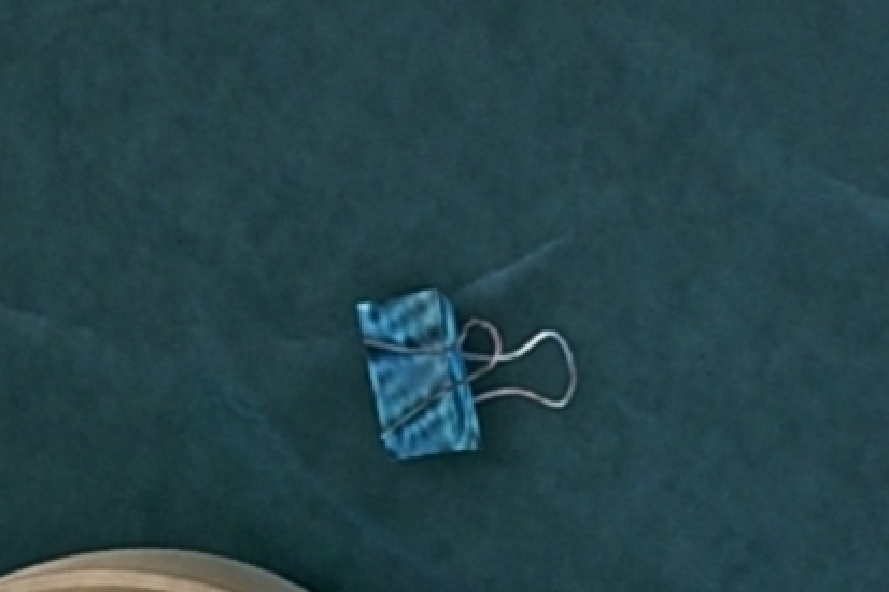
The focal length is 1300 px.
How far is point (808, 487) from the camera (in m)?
0.265
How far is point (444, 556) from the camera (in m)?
0.269
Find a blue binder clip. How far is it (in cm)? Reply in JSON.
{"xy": [427, 371], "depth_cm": 24.9}
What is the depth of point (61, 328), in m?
0.257
